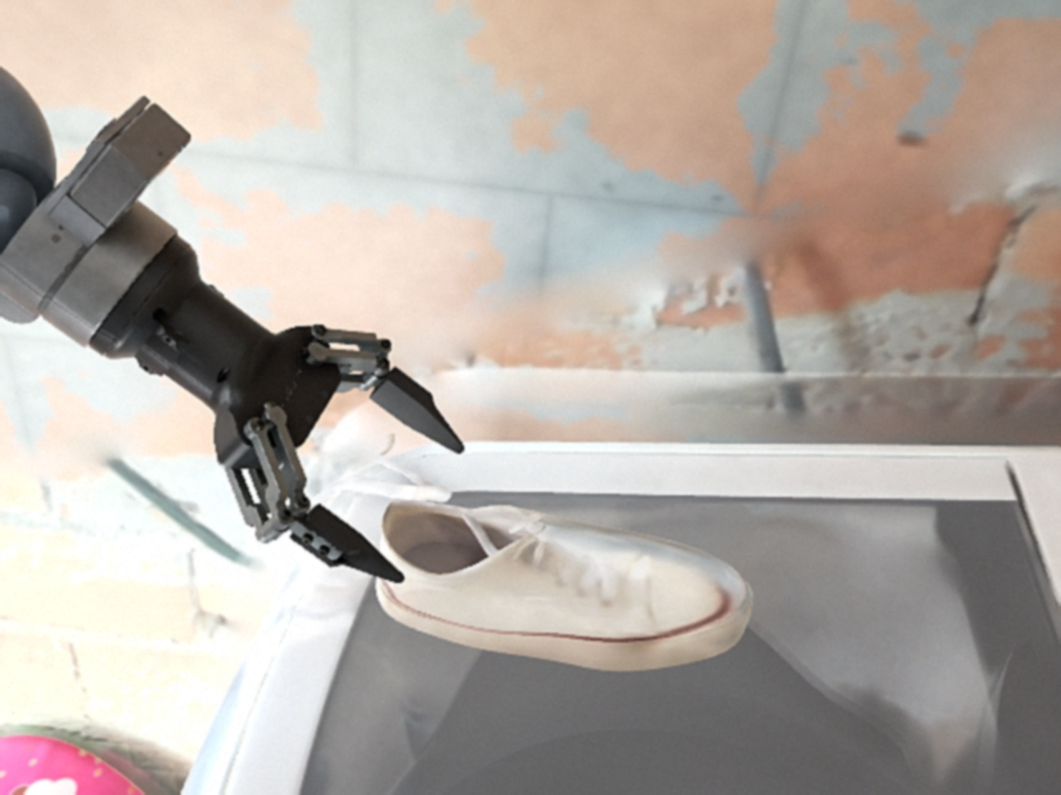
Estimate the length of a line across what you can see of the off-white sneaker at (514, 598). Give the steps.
Actual span ~ 7.9 cm
Edge pixels: (495, 650), (546, 513)
Span in the image = sqrt((546 - 495)**2 + (650 - 513)**2) = 146 px
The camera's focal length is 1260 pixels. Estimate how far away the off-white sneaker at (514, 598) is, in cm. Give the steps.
Distance = focal length * actual span / span in the image = 1260 * 7.9 / 146 = 68.2 cm
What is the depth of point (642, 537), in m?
0.676
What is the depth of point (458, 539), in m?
0.724
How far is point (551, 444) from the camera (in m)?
0.801
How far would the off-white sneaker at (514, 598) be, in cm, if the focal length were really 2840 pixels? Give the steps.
Distance = focal length * actual span / span in the image = 2840 * 7.9 / 146 = 153.7 cm
